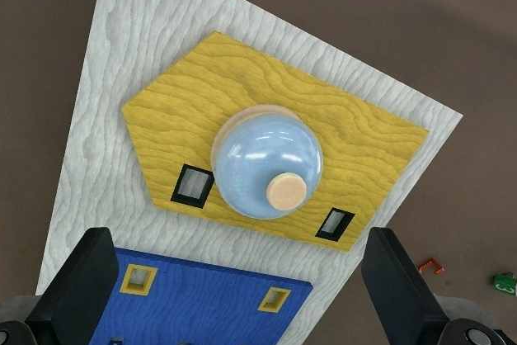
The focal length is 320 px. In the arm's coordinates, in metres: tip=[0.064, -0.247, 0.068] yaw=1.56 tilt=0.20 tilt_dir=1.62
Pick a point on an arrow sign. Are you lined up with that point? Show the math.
Arrow sign: pixel (185, 108)
Where the gripper would land: (222, 171)
Error right in the picture ≈ -0.015 m
Error up in the picture ≈ 0.027 m
Picture right, in the arm's axes = (cos(yaw), sin(yaw)) = (cos(1.56), sin(1.56)) = (0.011, 1.000)
Picture up, in the arm's axes = (-sin(yaw), cos(yaw)) = (-1.000, 0.011)
Move = error right · picture right + error up · picture up = -0.015 · (0.011, 1.000) + 0.027 · (-1.000, 0.011) = (-0.027, -0.015) m
New position = tip + move = (0.064, -0.247) + (-0.027, -0.015) = (0.037, -0.262) m
Distance to move = √((-0.027)² + (-0.015)²) = 0.031 m
Lined up (within 0.02 m)? 0.031 ≥ 0.02, so no
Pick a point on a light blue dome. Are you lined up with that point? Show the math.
Light blue dome: pixel (267, 177)
Where the gripper would land: (222, 171)
Error right in the picture ≈ 0.021 m
Error up in the picture ≈ 0.000 m
Picture right, in the arm's axes = (cos(yaw), sin(yaw)) = (cos(1.56), sin(1.56)) = (0.011, 1.000)
Picture up, in the arm's axes = (-sin(yaw), cos(yaw)) = (-1.000, 0.011)
Move = error right · picture right + error up · picture up = 0.021 · (0.011, 1.000) + 0.000 · (-1.000, 0.011) = (0.000, 0.021) m
New position = tip + move = (0.064, -0.247) + (0.000, 0.021) = (0.064, -0.226) m
Distance to move = √(0.000² + 0.021²) = 0.021 m
Lined up (within 0.02 m)? 0.021 ≥ 0.02, so no
